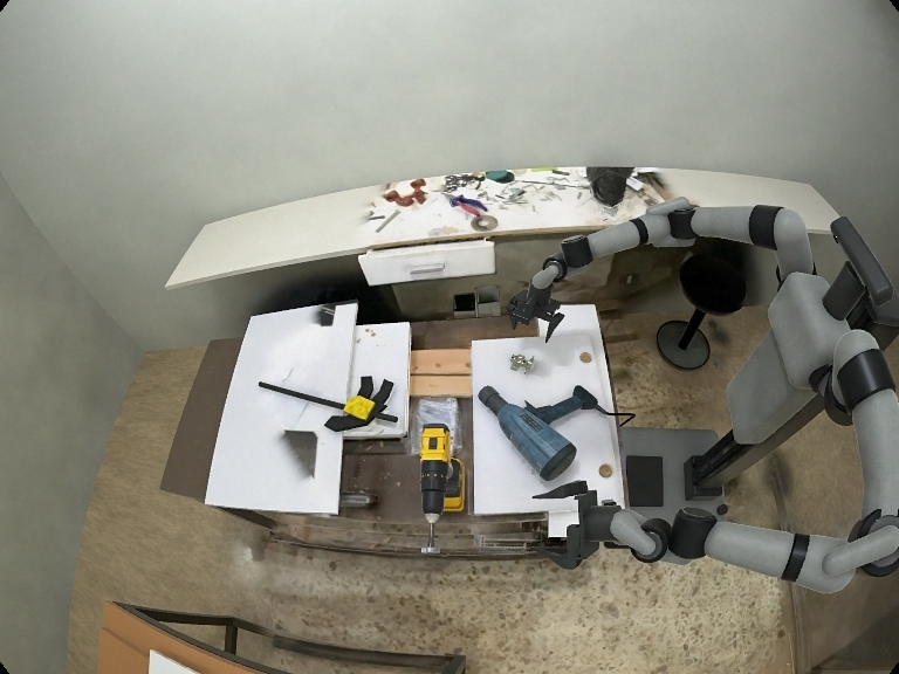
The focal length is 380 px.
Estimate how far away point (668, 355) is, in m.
1.735
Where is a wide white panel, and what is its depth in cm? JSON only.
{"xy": [261, 452], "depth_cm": 88.9}
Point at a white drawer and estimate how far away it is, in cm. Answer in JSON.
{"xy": [427, 262], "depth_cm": 115.7}
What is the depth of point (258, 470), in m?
0.857
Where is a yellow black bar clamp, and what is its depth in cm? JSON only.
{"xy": [362, 415], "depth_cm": 89.6}
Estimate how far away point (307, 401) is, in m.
0.968
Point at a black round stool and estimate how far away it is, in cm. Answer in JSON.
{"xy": [721, 282], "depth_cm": 135.0}
